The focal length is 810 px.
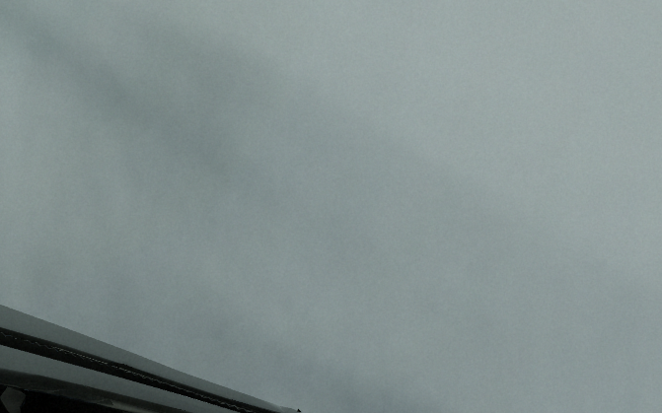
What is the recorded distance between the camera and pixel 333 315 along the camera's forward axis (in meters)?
0.19

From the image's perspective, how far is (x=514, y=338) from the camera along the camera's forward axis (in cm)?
16.5

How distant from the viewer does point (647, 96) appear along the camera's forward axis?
150 mm

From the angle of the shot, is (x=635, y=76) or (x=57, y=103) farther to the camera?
(x=57, y=103)

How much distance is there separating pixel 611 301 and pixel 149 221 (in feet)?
0.38

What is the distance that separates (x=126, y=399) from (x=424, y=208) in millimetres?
89

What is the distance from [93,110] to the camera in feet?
0.72

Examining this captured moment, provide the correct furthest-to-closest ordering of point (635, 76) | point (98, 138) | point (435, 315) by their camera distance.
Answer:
1. point (98, 138)
2. point (435, 315)
3. point (635, 76)

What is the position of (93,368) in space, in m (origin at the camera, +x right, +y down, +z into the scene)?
(-0.033, 0.023, 0.113)

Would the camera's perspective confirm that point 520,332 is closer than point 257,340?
Yes

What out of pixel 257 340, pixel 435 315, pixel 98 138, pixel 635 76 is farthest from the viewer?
pixel 98 138

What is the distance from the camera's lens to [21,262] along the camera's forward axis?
0.779 ft

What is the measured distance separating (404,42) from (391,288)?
0.175ft

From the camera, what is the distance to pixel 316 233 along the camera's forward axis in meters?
0.19

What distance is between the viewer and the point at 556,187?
0.523 feet

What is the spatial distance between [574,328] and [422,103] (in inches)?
2.18

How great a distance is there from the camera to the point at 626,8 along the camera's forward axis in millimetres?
151

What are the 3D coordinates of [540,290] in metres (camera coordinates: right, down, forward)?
(0.042, 0.017, 0.162)

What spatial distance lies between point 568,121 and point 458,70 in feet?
0.08

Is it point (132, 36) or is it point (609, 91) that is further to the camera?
point (132, 36)

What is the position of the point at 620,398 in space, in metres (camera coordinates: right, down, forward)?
(0.055, 0.037, 0.155)

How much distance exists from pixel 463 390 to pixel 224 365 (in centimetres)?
6.3

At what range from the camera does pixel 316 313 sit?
0.617 feet
